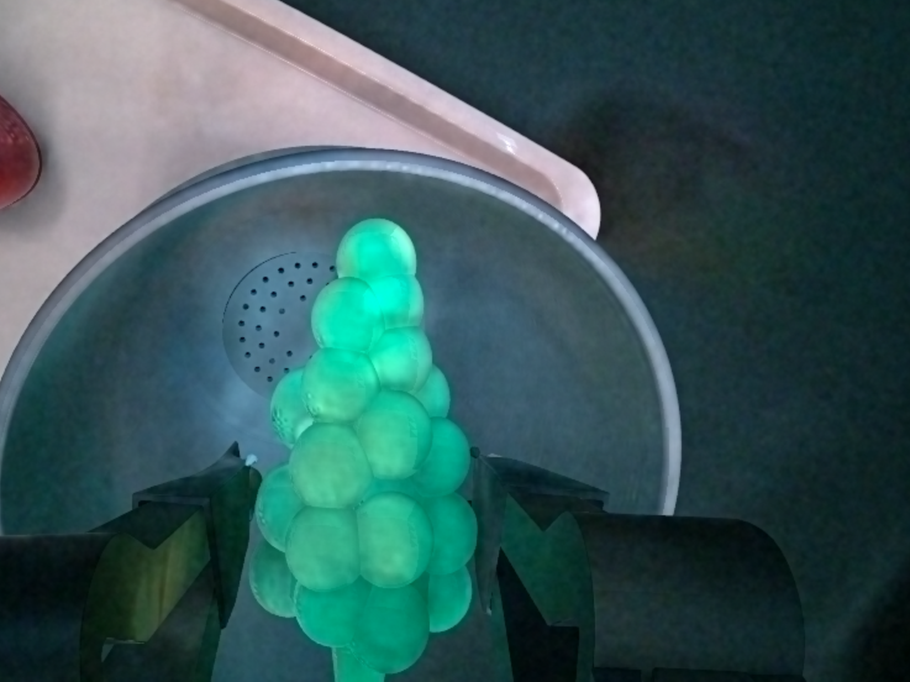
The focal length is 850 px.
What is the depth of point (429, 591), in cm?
14.8
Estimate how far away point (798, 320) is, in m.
0.284
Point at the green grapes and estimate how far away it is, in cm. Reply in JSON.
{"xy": [348, 488], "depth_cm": 13.5}
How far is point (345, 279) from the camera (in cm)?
14.2
